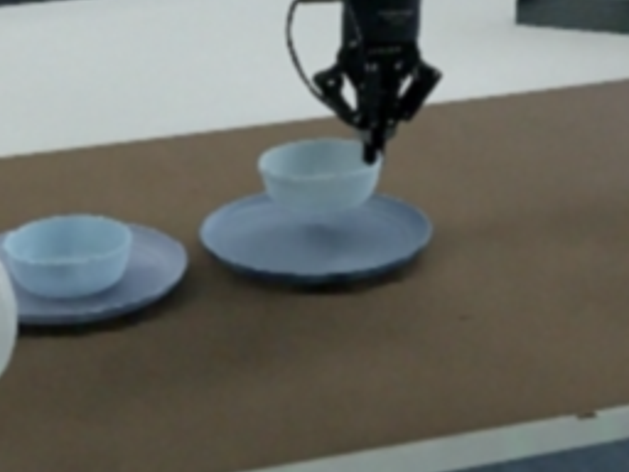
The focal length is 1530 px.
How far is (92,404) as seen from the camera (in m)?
1.223

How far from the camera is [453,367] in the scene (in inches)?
50.24

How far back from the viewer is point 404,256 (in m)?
1.446

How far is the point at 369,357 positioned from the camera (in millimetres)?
1295

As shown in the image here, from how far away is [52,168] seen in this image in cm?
175.4

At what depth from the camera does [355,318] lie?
4.485ft

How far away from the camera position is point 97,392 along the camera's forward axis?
1.242 metres

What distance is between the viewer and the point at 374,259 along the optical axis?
147.7 centimetres
